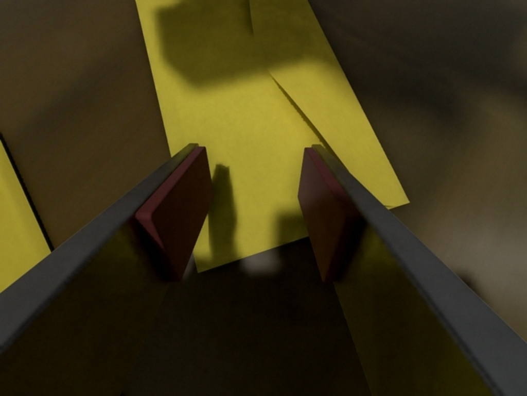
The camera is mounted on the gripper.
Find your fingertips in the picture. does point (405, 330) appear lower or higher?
lower
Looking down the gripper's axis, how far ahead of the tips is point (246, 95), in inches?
1.9 in
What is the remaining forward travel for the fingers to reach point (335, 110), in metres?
0.038 m
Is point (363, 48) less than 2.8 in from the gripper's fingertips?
no
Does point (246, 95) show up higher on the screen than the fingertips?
yes
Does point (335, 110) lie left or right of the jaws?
right
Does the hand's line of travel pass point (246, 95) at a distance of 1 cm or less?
no
